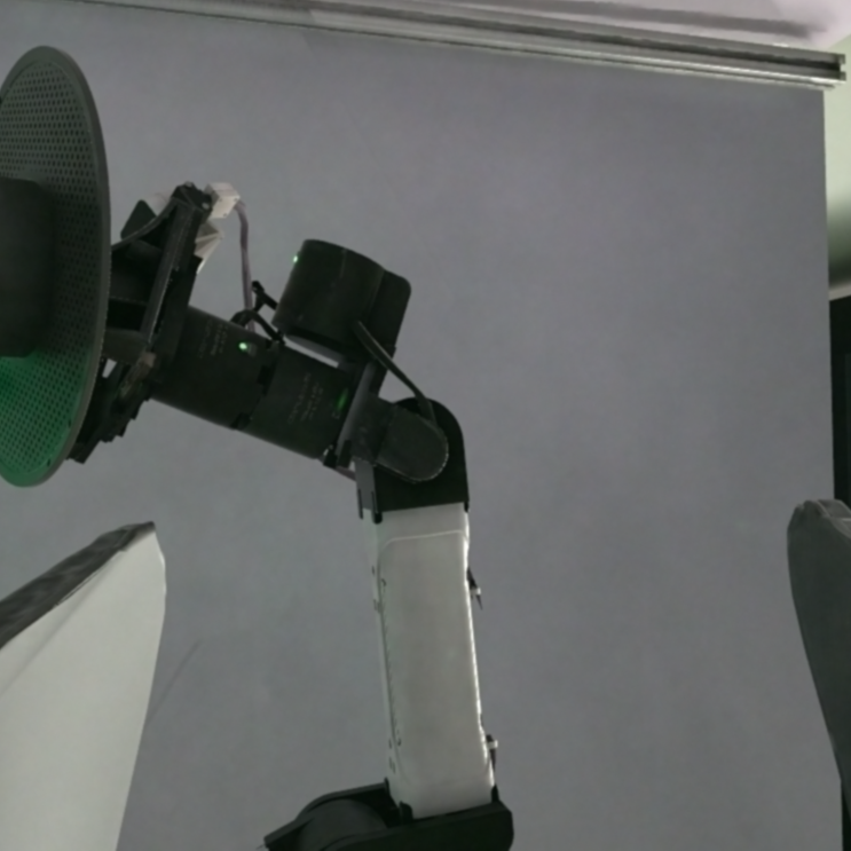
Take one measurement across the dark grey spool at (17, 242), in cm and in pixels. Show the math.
True size ≈ 20.0 cm
Opposite edges: (17, 60), (17, 486)
Size in pixels = 486 − 60 = 426 px
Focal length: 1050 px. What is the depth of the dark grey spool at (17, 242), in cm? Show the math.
Depth = focal length × true size ÷ size in pixels = 1050 × 20.0 ÷ 426 = 49.3 cm
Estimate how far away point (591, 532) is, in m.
1.042
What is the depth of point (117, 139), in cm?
92.4
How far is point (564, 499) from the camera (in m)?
1.035
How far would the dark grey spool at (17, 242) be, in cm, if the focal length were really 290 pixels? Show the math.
Depth = focal length × true size ÷ size in pixels = 290 × 20.0 ÷ 426 = 13.6 cm
